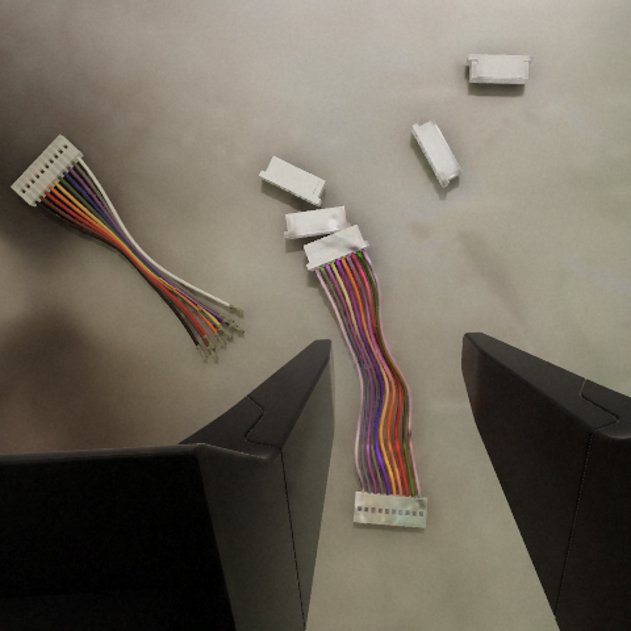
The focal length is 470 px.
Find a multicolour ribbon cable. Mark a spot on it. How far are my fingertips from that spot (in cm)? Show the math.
Where the fingertips would meet: at (397, 357), depth: about 11.3 cm
Multicolour ribbon cable: at (44, 179), depth: about 16.7 cm
Forward = object depth - fingertip depth = 16.7 - 11.3 = 5.4 cm
Right of the fingertips: about -12.3 cm
Down from the fingertips: about -5.9 cm
Total distance = sqrt(forward^2 + right^2 + down^2) = sqrt(5.4^2 + (-12.3)^2 + (-5.9)^2) = 14.7 cm
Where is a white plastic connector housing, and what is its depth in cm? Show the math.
Location: (306, 187)
Edge pixels: (268, 167), (321, 194)
Size in the image = sqrt((321 - 268)^2 + (194 - 167)^2) = 59 px
Real size: about 2.1 cm
Distance = focal length * real size / size in the image = 470 * 2.1 / 59 = 16.7 cm
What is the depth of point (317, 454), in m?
0.084
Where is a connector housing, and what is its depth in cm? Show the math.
Location: (490, 71)
Edge pixels: (469, 68), (528, 69)
Size in the image = sqrt((528 - 469)^2 + (69 - 68)^2) = 59 px
Real size: about 2.1 cm
Distance = focal length * real size / size in the image = 470 * 2.1 / 59 = 16.7 cm
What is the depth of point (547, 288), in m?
0.170
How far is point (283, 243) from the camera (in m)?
0.170
